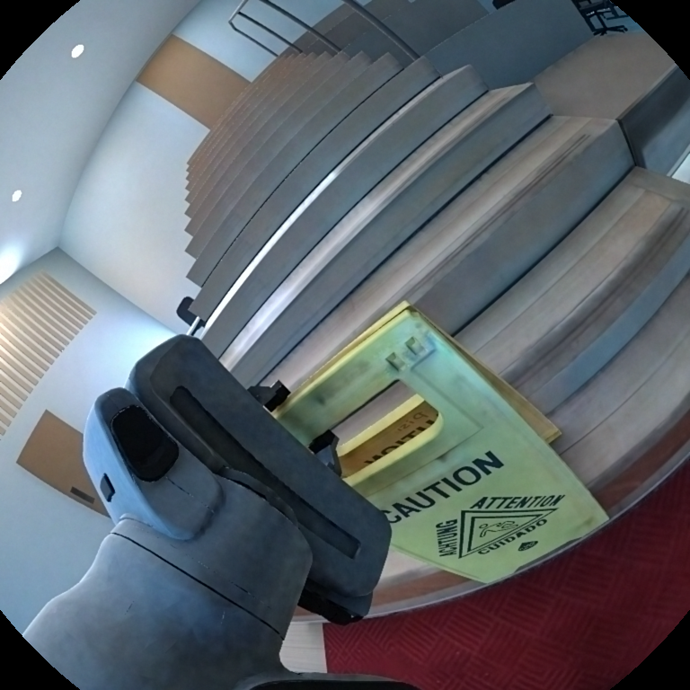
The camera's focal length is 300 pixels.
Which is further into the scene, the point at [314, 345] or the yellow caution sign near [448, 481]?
The point at [314, 345].
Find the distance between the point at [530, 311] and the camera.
About 0.634 metres.
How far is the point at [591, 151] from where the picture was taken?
About 0.491 metres.
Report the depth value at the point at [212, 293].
About 1.591 metres.
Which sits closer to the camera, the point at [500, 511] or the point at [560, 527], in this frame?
The point at [500, 511].
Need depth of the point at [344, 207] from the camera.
About 1.128 metres.
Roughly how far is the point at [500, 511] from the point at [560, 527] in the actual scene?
About 0.196 metres.
